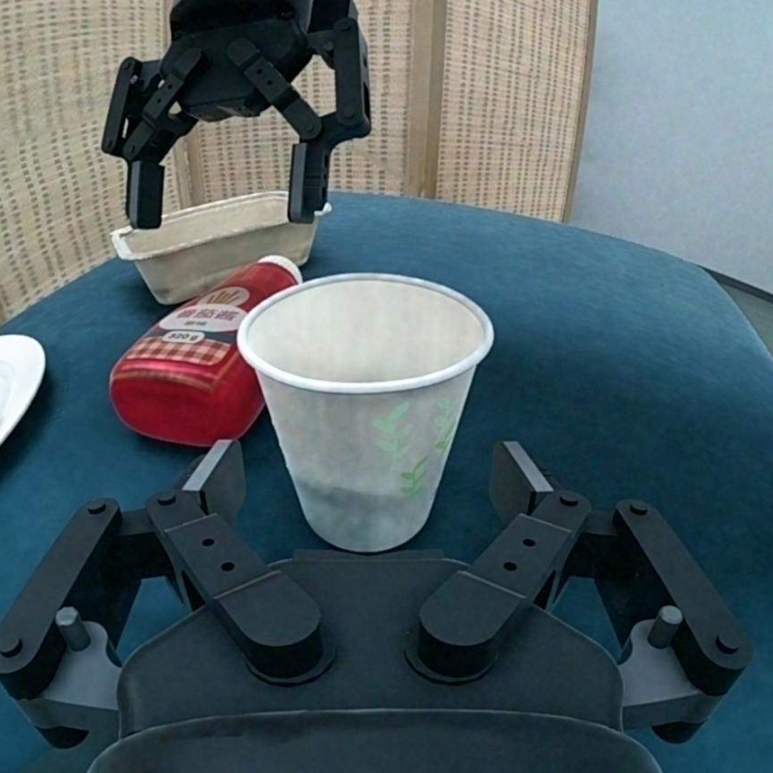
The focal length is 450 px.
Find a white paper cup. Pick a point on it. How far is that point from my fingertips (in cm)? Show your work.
Where the fingertips would meet: pixel (367, 459), depth ≈ 15.5 cm
White paper cup: pixel (388, 436), depth ≈ 11.9 cm
Forward = object depth − fingertip depth = 11.9 − 15.5 = -3.6 cm
Right of the fingertips ≈ 0.7 cm
Down from the fingertips ≈ -0.9 cm
Distance = √(forward² + right² + down²) = √((-3.6)² + 0.7² + (-0.9)²) = 3.8 cm
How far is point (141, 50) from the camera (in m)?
0.529
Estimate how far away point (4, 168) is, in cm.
41.5
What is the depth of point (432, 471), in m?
0.143
